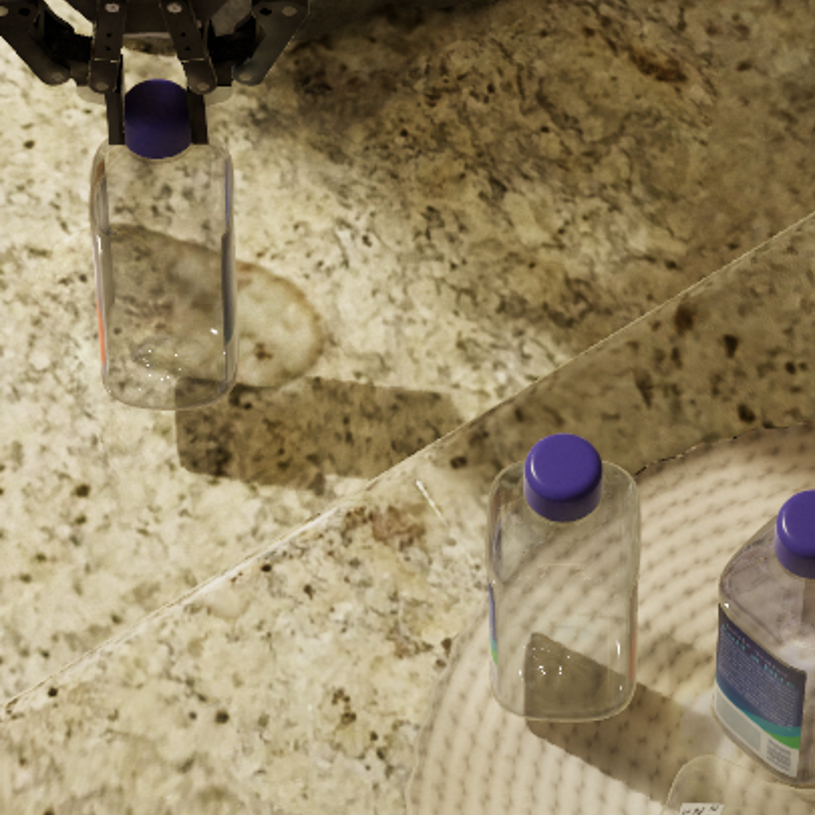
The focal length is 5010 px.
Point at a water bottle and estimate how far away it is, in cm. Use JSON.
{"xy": [542, 624], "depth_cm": 200.6}
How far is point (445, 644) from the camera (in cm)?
211.4
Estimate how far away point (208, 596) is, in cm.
212.2
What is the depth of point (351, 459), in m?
2.287
